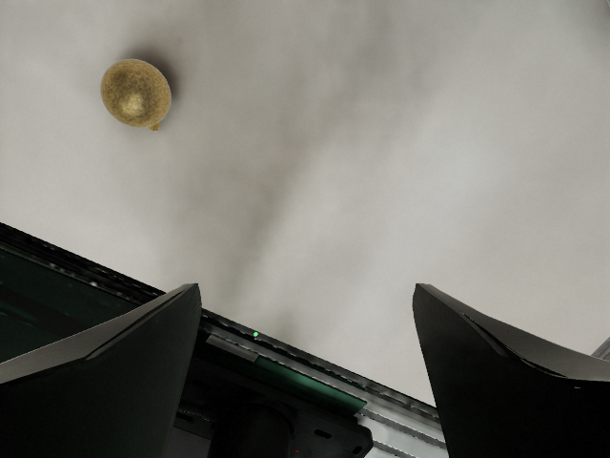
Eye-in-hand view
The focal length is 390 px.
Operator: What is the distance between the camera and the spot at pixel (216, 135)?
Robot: The camera is 26.0 cm from the spot at pixel (216, 135).
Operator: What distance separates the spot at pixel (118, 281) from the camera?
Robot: It's 32.2 cm away.
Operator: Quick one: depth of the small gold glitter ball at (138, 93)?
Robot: It's about 21.5 cm away.
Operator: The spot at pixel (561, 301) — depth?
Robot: 30.8 cm from the camera.
